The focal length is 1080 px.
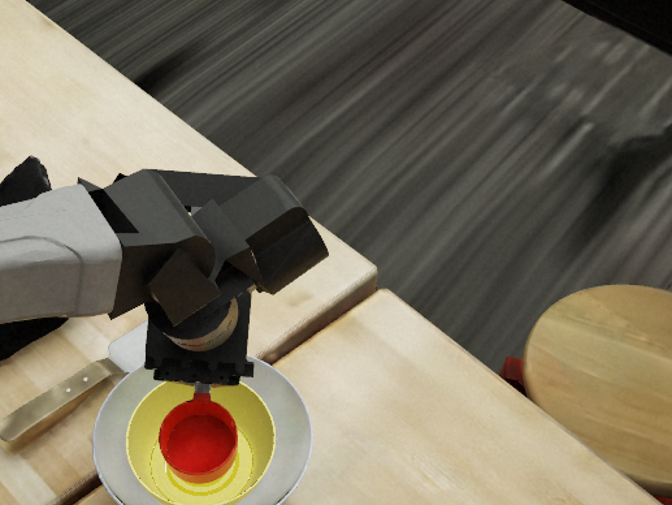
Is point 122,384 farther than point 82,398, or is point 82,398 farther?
point 82,398

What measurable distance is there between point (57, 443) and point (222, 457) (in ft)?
0.53

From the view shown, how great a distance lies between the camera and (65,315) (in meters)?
0.62

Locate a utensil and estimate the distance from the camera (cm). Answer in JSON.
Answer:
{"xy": [50, 402], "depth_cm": 93.9}

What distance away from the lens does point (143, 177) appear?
654 mm

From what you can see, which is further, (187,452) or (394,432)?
(394,432)

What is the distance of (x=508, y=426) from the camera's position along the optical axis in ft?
3.20

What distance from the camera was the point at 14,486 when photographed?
90.3 centimetres

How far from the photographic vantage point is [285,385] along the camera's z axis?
0.90 meters

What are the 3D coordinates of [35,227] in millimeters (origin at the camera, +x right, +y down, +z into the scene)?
(-166, -14, 592)

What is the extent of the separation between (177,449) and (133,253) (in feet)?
1.02

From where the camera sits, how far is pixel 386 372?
39.76 inches

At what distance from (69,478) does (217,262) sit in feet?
1.11

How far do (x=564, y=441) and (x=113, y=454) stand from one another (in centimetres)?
39.6

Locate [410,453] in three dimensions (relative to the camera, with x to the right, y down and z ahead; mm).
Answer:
(65, 176, 950)

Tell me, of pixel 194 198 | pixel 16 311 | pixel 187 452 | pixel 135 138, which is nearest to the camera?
pixel 16 311

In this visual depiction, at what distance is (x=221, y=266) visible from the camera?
0.67 m

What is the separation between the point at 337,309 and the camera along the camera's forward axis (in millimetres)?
1078

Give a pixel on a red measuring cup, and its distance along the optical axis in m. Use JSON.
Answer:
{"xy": [206, 450], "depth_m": 0.875}
